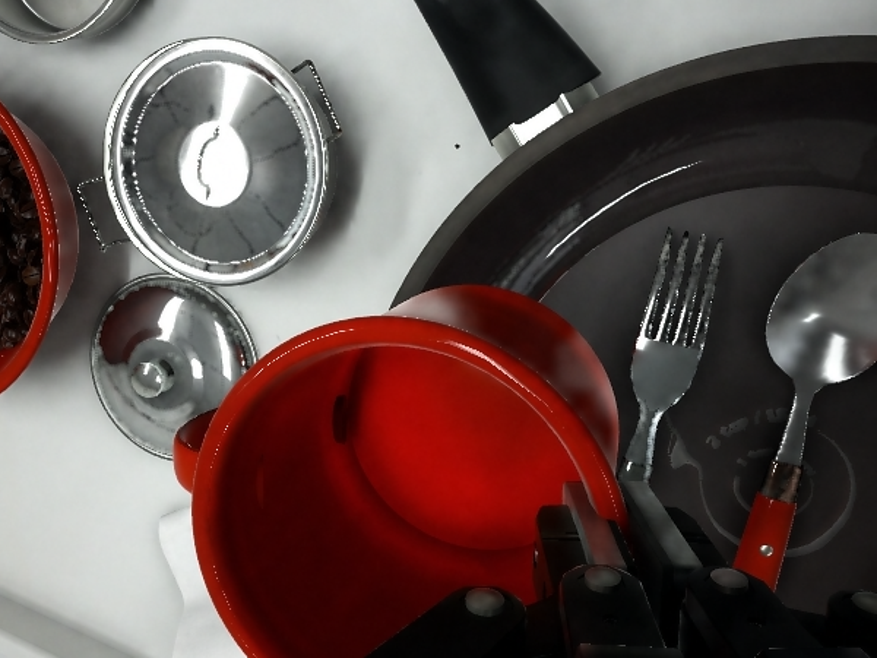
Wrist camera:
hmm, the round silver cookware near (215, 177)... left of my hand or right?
left

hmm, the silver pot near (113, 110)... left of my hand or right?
left

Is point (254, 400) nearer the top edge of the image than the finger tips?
Yes

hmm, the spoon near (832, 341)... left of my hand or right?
right

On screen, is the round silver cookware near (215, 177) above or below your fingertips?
Above

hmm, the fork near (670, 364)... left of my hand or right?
right

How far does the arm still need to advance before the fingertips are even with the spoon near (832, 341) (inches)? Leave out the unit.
5.4

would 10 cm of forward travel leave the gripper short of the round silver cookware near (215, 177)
Yes

